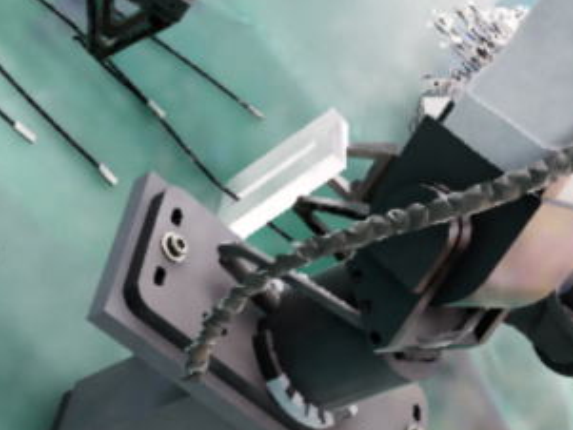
What's the distance between the single black cable @ [107, 175] and the point at [385, 204], in centimeters? A rough figure will do. Just the number.
=> 32
Need to know if the single black cable @ [107, 175] is further from the camera than the point at [115, 330]. Write 1 for yes and 0 for no.
=> 1
Estimate, in the real 3D scene, the distance from the white slotted block @ [282, 170] to the point at [117, 328]. Report lengths in centimeters. A rough figure will do. Just the number.
=> 33
Tell me how far it is between the point at [334, 318] and the point at [493, 252]. Report lengths in centimeters. A rough figure will do. Just the number.
=> 8
How far is the white slotted block @ [282, 170] from where the picture was taken, in centimeters? A rough figure will do. Just the number.
=> 71
How far away does the point at [334, 318] sit from the point where this was shot, in centimeters? A rough figure will do. Just the number.
=> 42
